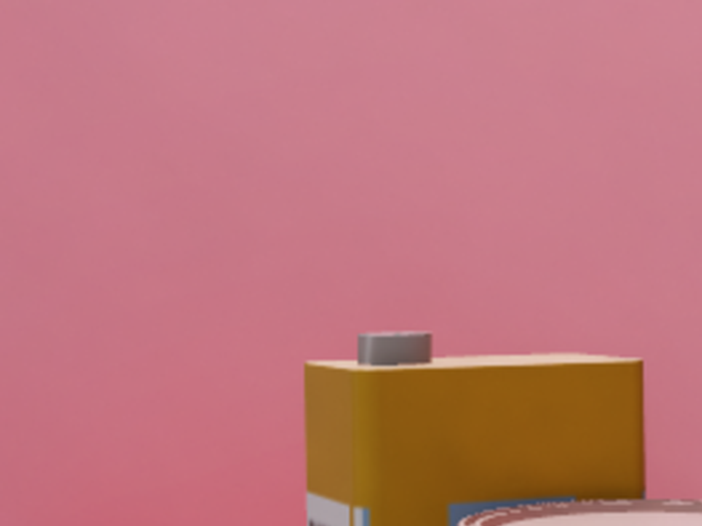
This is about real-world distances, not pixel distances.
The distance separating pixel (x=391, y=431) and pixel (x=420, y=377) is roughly 3.1 centimeters.
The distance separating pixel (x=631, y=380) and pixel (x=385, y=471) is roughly 14.5 centimeters.
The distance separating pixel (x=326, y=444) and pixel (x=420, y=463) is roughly 6.2 centimeters.
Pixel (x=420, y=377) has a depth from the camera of 102.3 centimeters.
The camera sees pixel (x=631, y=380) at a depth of 106.1 centimeters.
